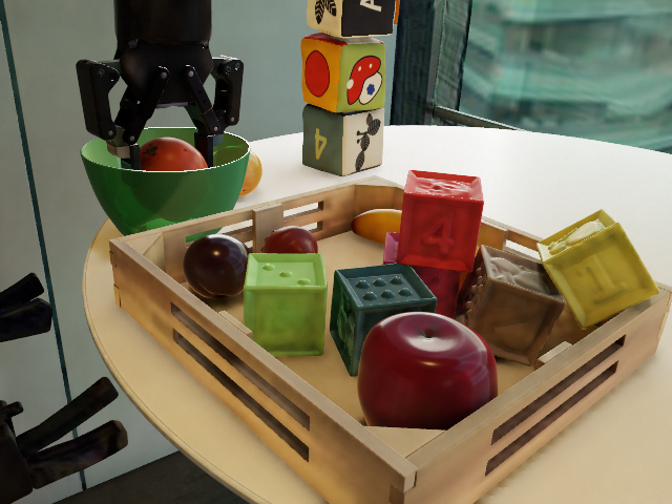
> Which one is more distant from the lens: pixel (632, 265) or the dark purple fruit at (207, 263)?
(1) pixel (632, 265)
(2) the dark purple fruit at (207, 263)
2
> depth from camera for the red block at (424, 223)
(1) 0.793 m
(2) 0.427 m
2
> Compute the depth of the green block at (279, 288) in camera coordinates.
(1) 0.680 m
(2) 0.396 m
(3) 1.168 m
2
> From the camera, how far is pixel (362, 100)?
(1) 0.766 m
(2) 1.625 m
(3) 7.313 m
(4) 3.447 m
1
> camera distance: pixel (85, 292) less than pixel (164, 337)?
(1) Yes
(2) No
2
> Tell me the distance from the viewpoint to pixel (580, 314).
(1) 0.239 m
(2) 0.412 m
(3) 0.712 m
2
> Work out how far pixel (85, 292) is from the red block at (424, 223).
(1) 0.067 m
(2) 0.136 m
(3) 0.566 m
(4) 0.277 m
4
